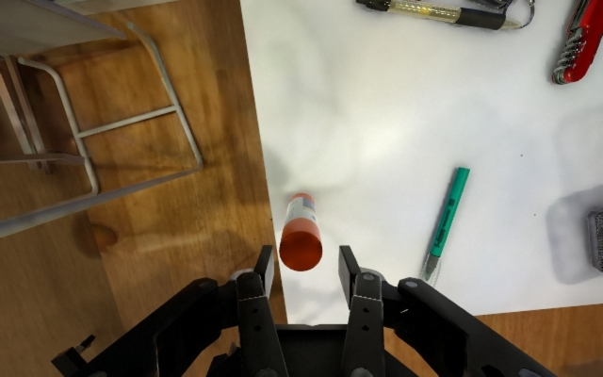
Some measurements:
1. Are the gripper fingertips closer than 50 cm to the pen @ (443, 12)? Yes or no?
Yes.
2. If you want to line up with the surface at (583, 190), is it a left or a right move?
Right.
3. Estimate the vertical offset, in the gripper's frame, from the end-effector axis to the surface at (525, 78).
Up 13.4 cm.
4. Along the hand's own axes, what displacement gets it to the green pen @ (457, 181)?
Right 14.8 cm, up 3.9 cm, forward 8.0 cm.
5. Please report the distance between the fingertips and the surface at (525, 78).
Roughly 25.9 cm.
